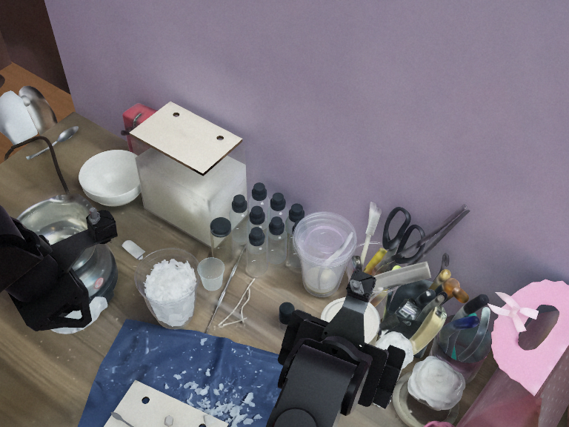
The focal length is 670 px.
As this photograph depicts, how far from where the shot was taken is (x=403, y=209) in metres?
0.924

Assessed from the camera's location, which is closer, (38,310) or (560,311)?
(38,310)

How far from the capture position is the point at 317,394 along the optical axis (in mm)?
625

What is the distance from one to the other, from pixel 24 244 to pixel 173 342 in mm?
379

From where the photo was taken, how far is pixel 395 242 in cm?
93.5

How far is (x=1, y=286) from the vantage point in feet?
2.181

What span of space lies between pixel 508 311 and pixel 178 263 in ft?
1.541

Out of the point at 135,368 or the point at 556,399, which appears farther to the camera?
the point at 135,368

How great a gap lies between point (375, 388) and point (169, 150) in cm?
49.0

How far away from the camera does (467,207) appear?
0.848m

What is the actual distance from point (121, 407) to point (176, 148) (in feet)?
1.252

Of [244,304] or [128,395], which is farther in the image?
[244,304]

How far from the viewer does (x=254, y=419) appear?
3.017 ft

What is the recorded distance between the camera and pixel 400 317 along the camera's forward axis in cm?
92.7

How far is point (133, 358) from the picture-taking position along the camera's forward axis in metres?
0.977

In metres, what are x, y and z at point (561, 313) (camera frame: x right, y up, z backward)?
(0.331, -0.119, -0.797)

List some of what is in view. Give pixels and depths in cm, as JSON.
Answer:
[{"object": "pink gift bag", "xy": [557, 371], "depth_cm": 77.0}, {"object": "white brush", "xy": [373, 222], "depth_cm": 95.5}, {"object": "navy blue sheet", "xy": [145, 360], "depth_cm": 97.5}, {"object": "clear plastic cup", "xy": [326, 250], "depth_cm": 97.5}, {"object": "white bowl", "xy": [119, 184], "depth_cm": 118.9}, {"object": "cream rectangular lid", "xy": [201, 155], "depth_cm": 100.9}]

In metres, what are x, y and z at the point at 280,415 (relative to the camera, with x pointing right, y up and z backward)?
(-0.004, -0.183, -0.607)
